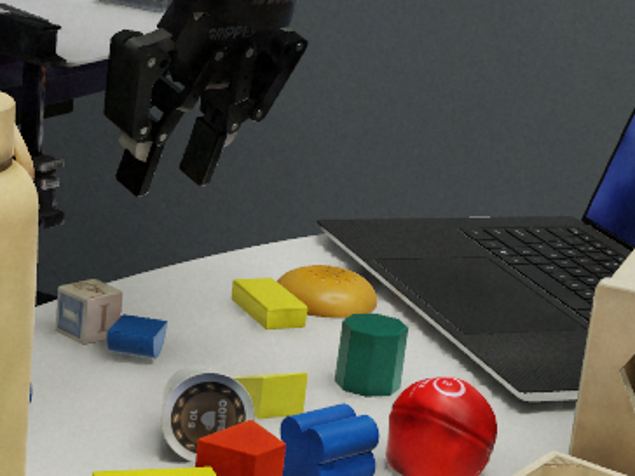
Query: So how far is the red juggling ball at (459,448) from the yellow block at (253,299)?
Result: 0.9 feet
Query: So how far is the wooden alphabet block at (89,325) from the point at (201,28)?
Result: 0.7 feet
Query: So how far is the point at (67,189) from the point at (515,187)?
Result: 2.6 feet
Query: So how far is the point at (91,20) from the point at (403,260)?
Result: 1.0 feet
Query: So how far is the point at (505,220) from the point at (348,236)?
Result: 0.5 feet
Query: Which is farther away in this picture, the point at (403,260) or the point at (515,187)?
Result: the point at (515,187)
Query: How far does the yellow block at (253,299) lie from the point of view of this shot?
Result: 3.8 feet
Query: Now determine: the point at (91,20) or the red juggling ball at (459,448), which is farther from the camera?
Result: the point at (91,20)
